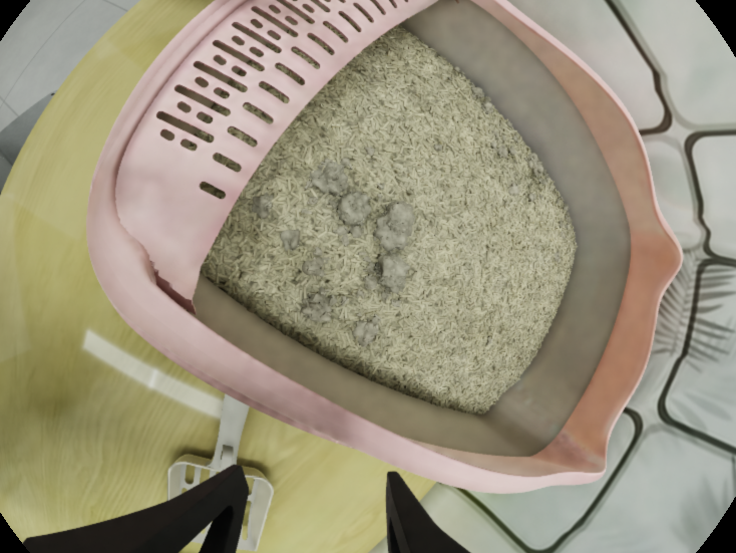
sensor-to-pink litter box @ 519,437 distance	25.8 cm.
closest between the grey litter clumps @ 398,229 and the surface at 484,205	The grey litter clumps @ 398,229.
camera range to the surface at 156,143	9.8 cm.
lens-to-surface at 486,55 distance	19.6 cm.
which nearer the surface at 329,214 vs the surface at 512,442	The surface at 329,214.
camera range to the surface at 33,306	14.3 cm.
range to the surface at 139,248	9.1 cm.
